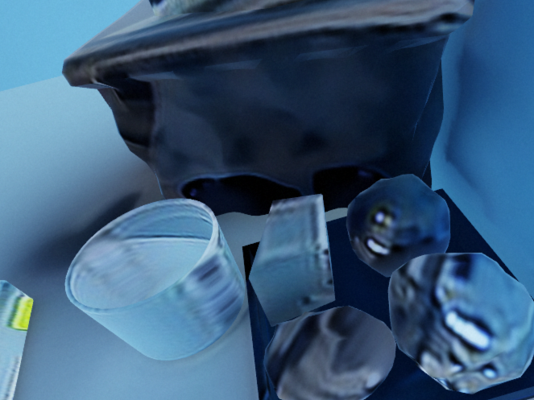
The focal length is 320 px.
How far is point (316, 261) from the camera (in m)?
0.130
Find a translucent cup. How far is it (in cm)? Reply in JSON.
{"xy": [179, 255], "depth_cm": 18.6}
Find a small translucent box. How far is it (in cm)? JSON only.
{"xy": [287, 241], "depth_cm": 13.0}
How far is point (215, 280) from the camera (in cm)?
13.8
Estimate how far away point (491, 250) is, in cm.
14.5
